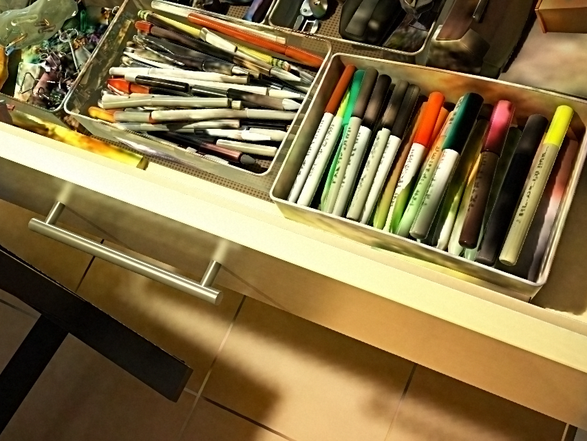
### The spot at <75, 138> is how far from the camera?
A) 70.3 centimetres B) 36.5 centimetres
A)

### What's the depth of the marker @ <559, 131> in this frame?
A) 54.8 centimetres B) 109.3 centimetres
A)

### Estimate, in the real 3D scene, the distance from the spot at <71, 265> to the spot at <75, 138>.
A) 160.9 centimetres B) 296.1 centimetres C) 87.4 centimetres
C)

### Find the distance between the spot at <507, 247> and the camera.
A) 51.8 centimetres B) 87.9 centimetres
A)

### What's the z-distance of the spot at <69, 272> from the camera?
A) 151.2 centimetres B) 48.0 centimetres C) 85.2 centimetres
A)

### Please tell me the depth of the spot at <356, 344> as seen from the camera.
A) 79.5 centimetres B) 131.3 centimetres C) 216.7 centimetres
B)

